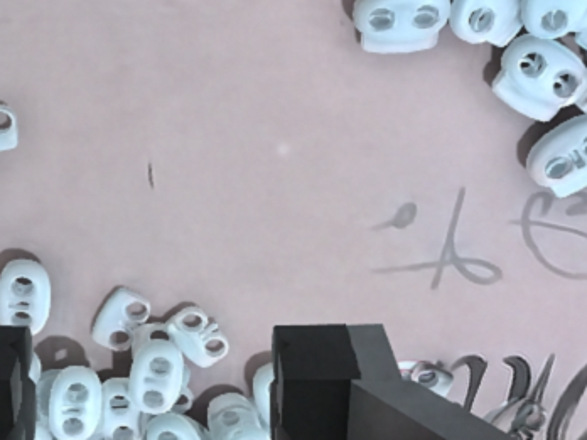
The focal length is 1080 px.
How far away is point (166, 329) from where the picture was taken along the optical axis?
28.6 centimetres

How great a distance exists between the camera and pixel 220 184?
27.4 centimetres

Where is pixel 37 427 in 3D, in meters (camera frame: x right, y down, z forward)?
(-0.068, 0.055, 0.278)

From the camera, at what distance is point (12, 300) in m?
0.278

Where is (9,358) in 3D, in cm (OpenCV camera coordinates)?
(-3.5, 1.7, 13.0)

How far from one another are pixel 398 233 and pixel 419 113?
3.3 cm

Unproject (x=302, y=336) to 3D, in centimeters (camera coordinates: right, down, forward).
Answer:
(0.1, 1.5, 13.9)

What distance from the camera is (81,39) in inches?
10.01

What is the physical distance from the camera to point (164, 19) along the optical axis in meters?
0.255

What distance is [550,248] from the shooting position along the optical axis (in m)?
0.293

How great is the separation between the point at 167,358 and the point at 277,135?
2.54 inches

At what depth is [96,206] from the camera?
0.273 metres

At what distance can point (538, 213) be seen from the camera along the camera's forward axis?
28.8cm

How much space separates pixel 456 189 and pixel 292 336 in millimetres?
151

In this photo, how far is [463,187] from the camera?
0.925 ft

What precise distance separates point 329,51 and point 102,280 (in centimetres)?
8.4

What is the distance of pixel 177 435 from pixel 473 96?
0.117 metres
